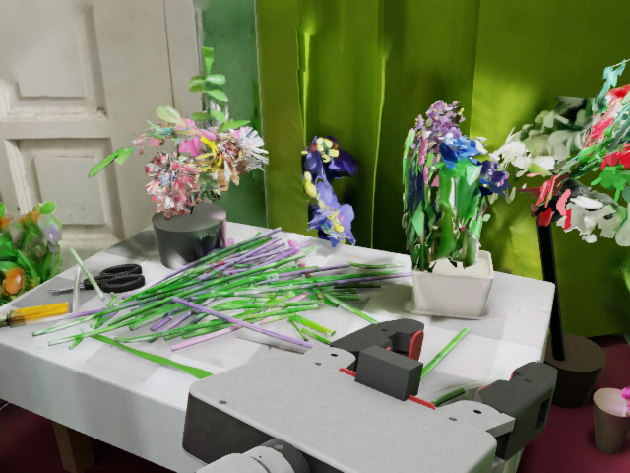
the orange lighter at <45, 313> ↔ pixel <187, 356> distance: 19.3 cm
depth at the potted flowers at <181, 243>: 86.8 cm
estimated depth of the orange lighter at <45, 313>: 78.0 cm
depth diff pixel <60, 154> - the purple rod at <235, 246>: 17.6 cm
farther item, pixel <355, 445> vs pixel <112, 385>: pixel <112, 385>
pixel <194, 231> camera depth: 86.1 cm
depth reading for pixel <187, 356>: 71.7 cm
distance between pixel <60, 154> and the potted flowers at <181, 243>: 35.2 cm
